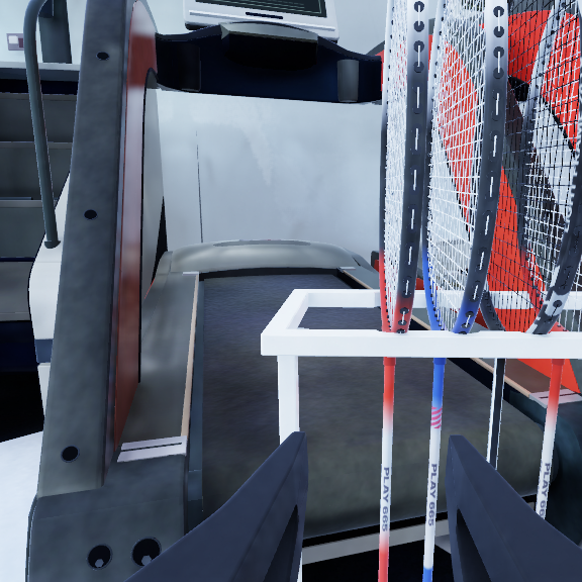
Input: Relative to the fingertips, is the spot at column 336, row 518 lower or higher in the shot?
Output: lower
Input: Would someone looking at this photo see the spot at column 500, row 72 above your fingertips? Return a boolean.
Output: true
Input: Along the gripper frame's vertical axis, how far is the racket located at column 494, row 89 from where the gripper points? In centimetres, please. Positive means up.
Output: +6.7
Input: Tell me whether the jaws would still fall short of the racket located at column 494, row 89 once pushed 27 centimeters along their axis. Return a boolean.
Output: false
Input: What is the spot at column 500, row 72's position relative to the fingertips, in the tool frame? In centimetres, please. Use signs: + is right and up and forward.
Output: +5.1, +7.3, +14.7
